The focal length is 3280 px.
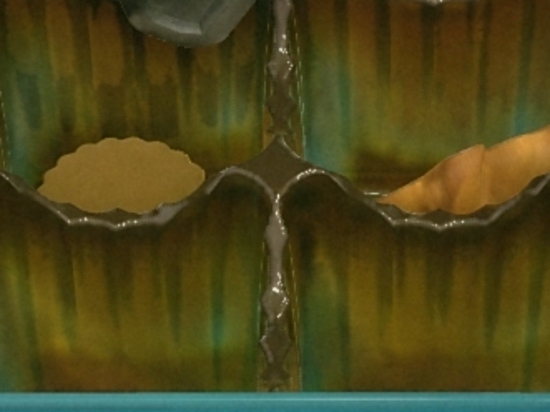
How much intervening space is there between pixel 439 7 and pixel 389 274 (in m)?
0.045

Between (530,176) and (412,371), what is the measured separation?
0.108 feet

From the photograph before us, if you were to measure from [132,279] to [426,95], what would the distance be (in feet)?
0.194

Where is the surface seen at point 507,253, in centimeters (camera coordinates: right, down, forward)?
(3.1, 0.6, 44.0)

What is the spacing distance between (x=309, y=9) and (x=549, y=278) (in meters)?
0.054

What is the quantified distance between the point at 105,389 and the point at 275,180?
5.0cm

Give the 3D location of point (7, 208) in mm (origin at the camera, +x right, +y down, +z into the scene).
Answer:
(-35, 0, 435)

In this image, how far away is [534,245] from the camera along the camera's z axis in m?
0.437

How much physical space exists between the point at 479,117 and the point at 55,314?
7.3cm

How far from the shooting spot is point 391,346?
0.452 meters

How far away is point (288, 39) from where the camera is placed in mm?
456

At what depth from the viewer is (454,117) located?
481 millimetres

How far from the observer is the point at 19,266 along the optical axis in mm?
443

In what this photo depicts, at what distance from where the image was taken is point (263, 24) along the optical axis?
465 mm

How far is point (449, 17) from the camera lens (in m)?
0.467

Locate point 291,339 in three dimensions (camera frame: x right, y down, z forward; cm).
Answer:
(0.2, 1.8, 43.0)

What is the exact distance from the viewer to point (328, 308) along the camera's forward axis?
447mm

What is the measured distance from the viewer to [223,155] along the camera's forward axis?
0.487m
